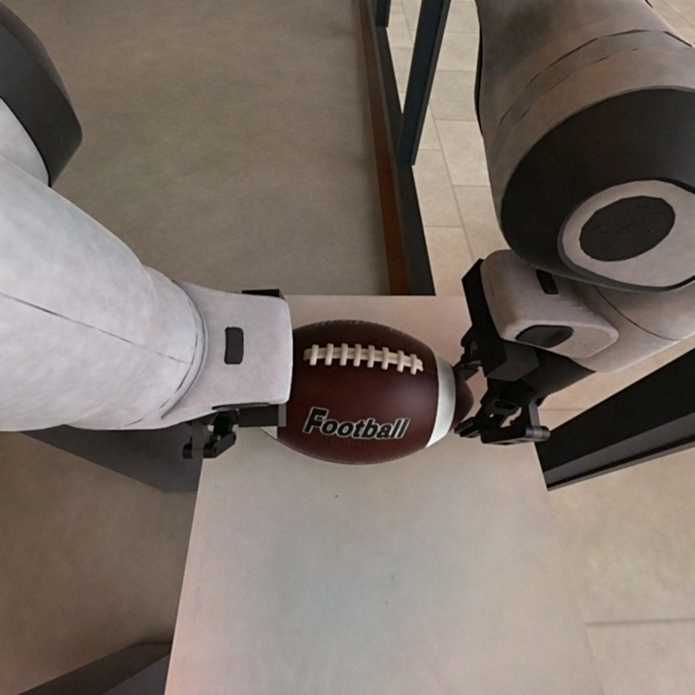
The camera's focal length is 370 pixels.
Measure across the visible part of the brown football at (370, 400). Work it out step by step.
Physical size ≈ 13.6 cm
Opposite edges: (348, 464), (395, 329)
Apparent size = √((395 − 348)² + (464 − 329)²) = 143 px
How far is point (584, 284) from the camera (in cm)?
23.0
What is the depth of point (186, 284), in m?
0.208
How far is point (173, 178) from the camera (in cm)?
179.4
